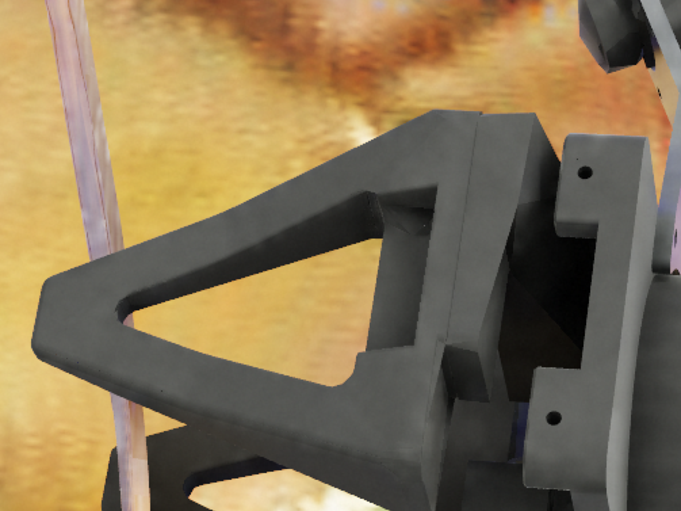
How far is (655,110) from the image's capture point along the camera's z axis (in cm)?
102.7

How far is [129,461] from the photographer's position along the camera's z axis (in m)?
0.667

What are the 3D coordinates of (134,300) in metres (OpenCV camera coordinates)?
(-0.035, 0.008, 0.668)

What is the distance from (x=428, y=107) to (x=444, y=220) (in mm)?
380

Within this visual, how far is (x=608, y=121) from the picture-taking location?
3.352ft

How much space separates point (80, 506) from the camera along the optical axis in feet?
3.215

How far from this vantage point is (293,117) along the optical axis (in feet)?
3.346

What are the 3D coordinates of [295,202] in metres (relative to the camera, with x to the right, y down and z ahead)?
(-0.007, -0.009, 0.662)

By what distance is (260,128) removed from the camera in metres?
1.017

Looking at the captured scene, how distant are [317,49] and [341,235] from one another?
1.207ft

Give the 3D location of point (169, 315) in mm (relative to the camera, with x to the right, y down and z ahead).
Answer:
(-43, 15, 1010)

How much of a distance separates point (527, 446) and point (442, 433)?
0.073 ft

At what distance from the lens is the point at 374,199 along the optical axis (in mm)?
657

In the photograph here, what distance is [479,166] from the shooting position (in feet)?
2.131

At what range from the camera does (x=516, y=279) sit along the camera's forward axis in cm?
66.6
